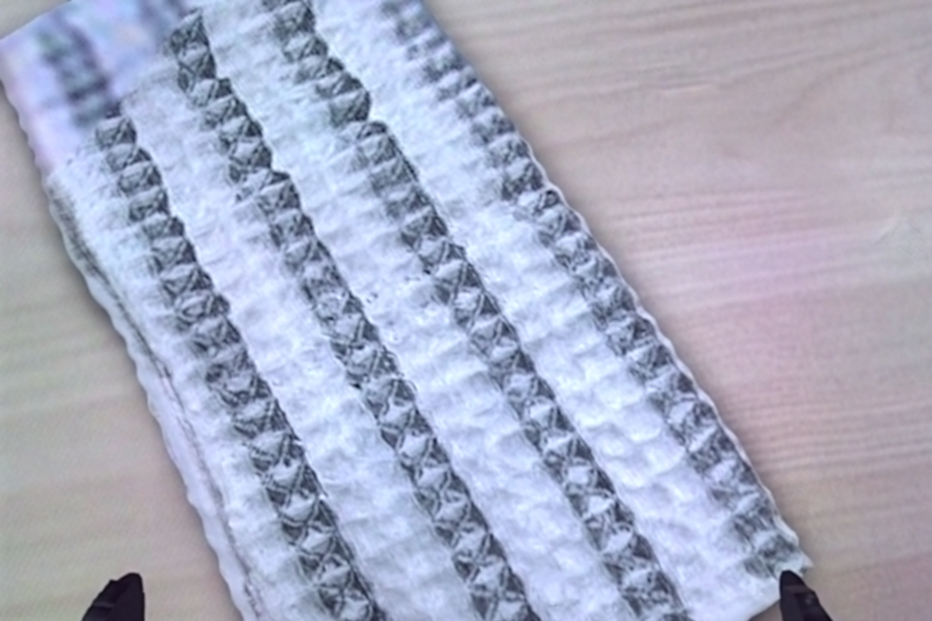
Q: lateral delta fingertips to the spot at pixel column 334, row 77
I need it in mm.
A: Left by 48 mm
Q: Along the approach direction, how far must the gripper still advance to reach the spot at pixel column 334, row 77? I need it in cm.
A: 14.6 cm
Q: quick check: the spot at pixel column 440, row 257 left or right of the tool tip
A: Left
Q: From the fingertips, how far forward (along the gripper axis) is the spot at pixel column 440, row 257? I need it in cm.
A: 9.8 cm
